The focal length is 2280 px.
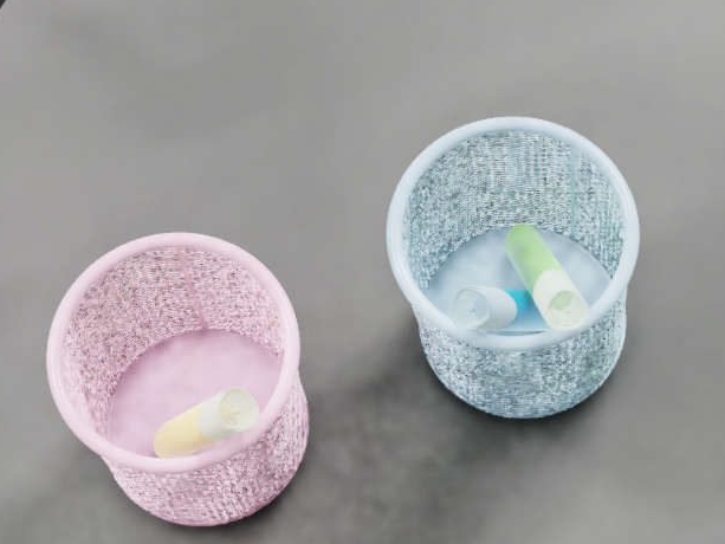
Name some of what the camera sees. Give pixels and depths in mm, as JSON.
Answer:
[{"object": "green marker", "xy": [531, 252], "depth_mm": 854}, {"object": "pink cup", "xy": [146, 392], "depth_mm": 907}, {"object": "blue cup", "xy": [490, 386], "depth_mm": 875}]

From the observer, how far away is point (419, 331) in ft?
2.990

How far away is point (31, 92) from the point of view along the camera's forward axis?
3.149 feet

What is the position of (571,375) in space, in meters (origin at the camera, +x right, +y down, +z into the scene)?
(0.079, 0.039, 0.859)

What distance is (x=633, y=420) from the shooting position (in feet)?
2.929

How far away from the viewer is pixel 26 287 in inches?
36.58

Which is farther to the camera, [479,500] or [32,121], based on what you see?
[32,121]

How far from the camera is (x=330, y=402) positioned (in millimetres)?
903

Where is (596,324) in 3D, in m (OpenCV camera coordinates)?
(0.084, 0.019, 0.820)

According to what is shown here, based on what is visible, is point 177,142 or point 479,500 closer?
point 479,500

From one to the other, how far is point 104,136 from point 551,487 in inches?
9.36

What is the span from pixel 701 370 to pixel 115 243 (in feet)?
0.796

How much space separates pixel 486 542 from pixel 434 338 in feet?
0.294

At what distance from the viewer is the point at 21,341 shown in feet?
3.022

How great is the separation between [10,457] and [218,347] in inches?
3.66

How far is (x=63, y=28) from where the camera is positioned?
0.969 meters

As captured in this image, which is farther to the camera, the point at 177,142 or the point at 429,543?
the point at 177,142

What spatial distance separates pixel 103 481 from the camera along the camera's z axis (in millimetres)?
898
